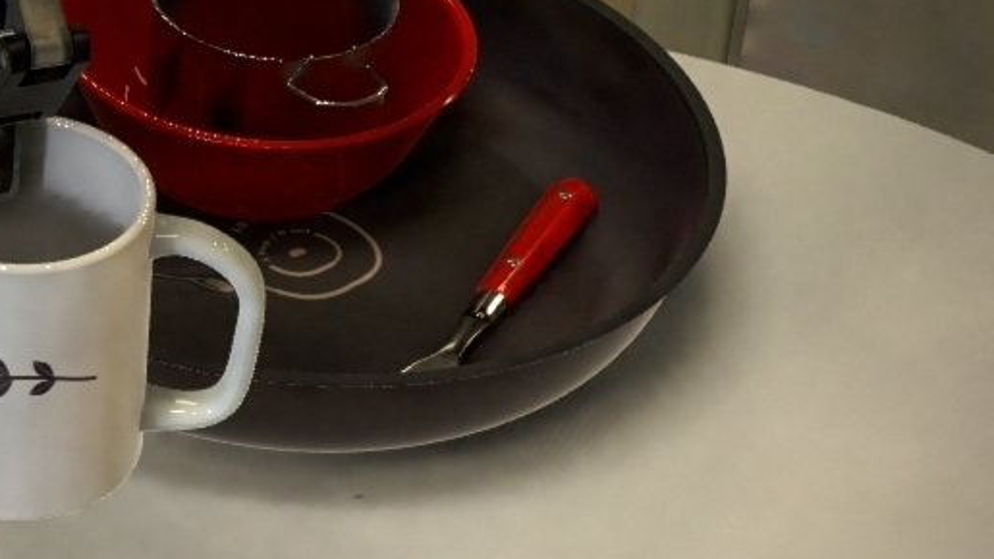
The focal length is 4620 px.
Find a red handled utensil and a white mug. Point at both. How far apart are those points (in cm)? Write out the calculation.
Red handled utensil: pixel (500, 282), depth ≈ 169.5 cm
White mug: pixel (8, 398), depth ≈ 137.1 cm
Gap across the image ≈ 15.9 cm
Depth gap = 169.5 − 137.1 = 32.4 cm
Distance = √(gap across the image² + depth gap²) = √(15.9² + 32.4²) = 36.1 cm
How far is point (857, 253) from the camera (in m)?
1.760
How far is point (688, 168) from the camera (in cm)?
171.7
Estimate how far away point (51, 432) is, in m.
1.382
